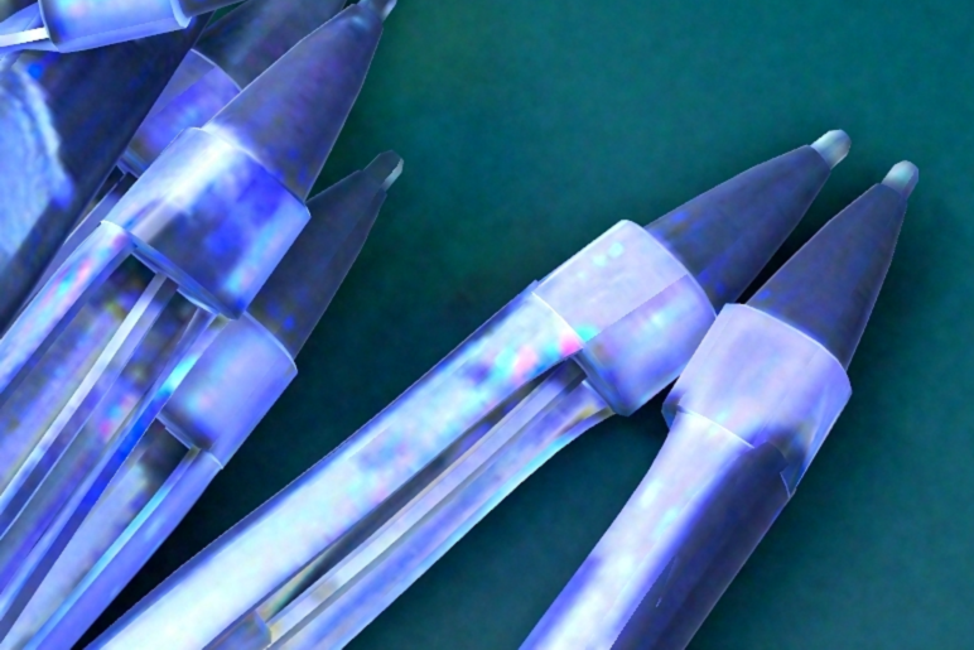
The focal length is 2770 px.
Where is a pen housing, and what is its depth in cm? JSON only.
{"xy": [722, 457], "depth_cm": 37.3}
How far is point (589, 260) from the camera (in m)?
0.389
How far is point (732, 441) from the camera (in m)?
0.373
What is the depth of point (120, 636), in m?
0.370
